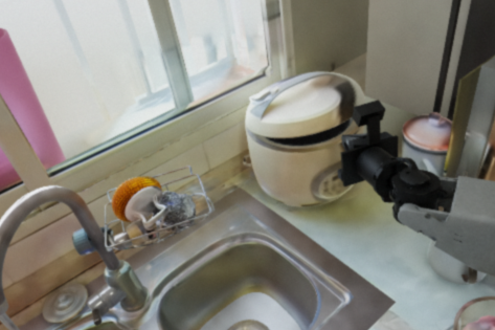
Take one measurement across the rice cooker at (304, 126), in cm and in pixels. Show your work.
Actual size ≈ 29.2 cm
Edges: (300, 206), (307, 72)
Size in pixels = √((307 - 300)² + (206 - 72)²) = 134 px
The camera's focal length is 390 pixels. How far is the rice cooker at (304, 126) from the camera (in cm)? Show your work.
Distance from the camera = focal length × actual size / size in pixels = 390 × 29.2 / 134 = 85.0 cm
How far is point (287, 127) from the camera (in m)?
0.75
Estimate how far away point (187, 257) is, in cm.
83.1
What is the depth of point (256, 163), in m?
0.86
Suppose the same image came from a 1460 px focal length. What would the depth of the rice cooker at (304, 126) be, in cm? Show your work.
Distance from the camera = focal length × actual size / size in pixels = 1460 × 29.2 / 134 = 318.1 cm
